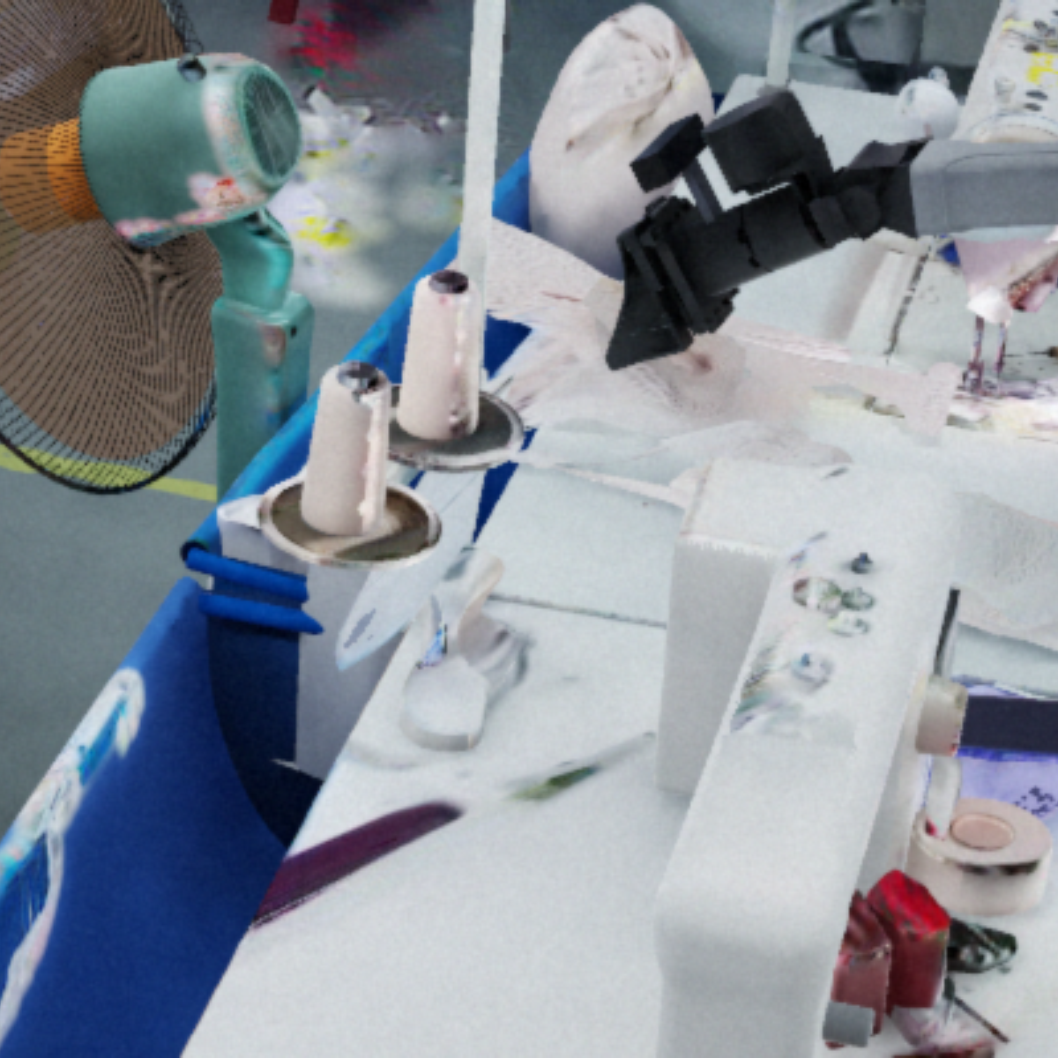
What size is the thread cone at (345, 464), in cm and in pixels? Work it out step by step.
True span ≈ 10.9 cm
Edges: (341, 536), (351, 360)
Span in pixels = √((351 − 341)² + (536 − 360)²) = 176 px
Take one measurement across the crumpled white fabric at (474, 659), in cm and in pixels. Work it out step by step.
True span ≈ 6.7 cm
Edges: (423, 634), (507, 675)
Span in pixels = √((507 − 423)² + (675 − 634)²) = 93 px
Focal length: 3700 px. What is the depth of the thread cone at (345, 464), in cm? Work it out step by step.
Distance from the camera = focal length × true span / span in pixels = 3700 × 10.9 / 176 = 229.1 cm
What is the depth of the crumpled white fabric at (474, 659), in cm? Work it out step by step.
Distance from the camera = focal length × true span / span in pixels = 3700 × 6.7 / 93 = 266.6 cm
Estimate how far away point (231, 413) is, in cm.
290.3
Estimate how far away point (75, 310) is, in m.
2.748
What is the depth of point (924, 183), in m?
2.651
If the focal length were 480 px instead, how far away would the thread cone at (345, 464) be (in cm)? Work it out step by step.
Distance from the camera = focal length × true span / span in pixels = 480 × 10.9 / 176 = 29.7 cm
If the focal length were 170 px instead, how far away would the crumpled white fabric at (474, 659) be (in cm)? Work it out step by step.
Distance from the camera = focal length × true span / span in pixels = 170 × 6.7 / 93 = 12.2 cm
